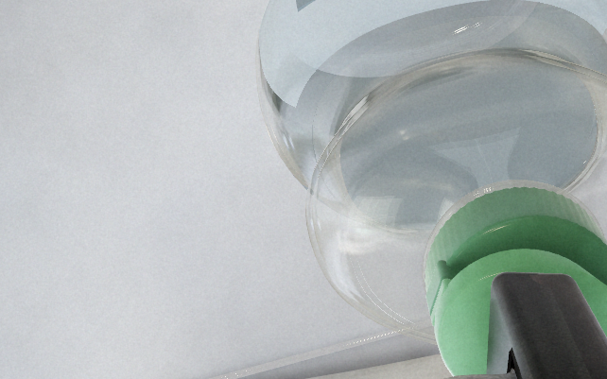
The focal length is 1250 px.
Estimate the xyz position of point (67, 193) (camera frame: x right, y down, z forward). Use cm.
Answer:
(-7.8, 0.1, 41.4)

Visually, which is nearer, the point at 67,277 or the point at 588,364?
the point at 588,364

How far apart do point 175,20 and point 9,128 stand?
65 mm

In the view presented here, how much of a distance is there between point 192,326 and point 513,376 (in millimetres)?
300

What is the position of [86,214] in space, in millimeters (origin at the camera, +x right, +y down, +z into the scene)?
(-72, 8, 417)

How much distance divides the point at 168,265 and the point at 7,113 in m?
0.074

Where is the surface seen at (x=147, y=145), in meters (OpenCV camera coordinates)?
(-0.051, -0.015, 0.408)

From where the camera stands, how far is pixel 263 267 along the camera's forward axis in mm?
426

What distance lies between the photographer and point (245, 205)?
0.417 m

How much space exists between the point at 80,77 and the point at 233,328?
4.03 inches

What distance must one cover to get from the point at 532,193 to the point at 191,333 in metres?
0.259

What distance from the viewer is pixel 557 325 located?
5.84 inches

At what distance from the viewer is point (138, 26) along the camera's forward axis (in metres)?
0.393

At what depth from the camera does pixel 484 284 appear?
17.4cm

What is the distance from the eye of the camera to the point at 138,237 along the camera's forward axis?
16.57 inches

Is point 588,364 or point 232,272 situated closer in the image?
point 588,364

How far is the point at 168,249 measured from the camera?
1.387 feet

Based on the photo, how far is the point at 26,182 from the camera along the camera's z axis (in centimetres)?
41.3

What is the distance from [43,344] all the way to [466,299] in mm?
287

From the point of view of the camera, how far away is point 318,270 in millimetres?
426
